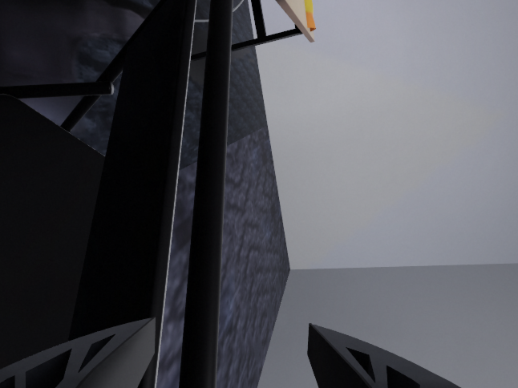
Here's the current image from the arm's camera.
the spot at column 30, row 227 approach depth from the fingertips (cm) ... 34.4
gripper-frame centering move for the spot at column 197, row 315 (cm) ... 1.6 to the left / 1.3 down
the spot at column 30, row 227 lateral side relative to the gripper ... left
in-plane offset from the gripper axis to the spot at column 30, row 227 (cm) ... 26.3 to the left / 4.1 down
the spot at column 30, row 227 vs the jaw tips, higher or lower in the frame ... higher
